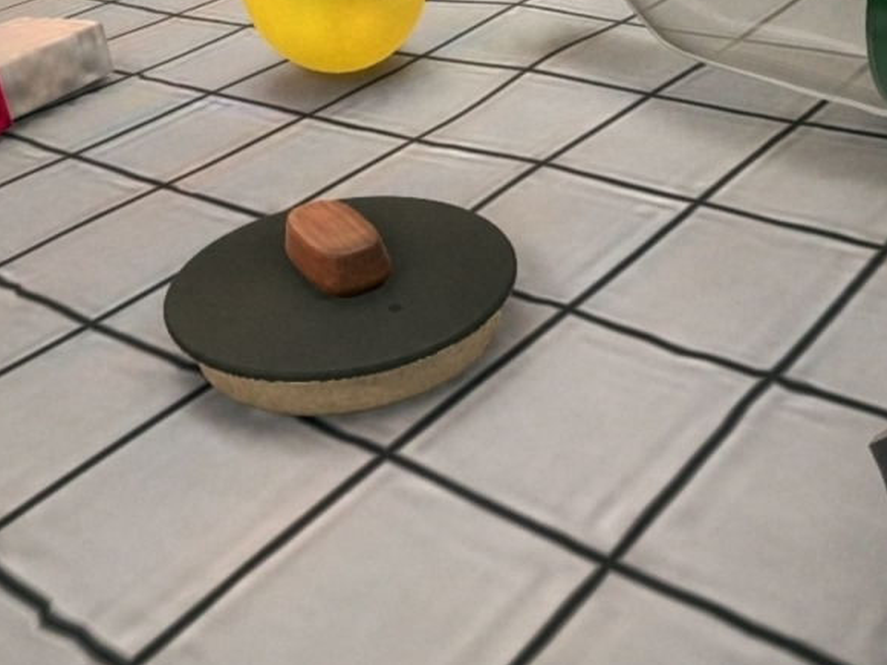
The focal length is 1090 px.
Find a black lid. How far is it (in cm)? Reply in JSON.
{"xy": [251, 326], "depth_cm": 17.2}
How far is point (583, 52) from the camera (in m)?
0.301
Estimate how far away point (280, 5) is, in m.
0.282
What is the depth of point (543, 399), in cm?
16.9
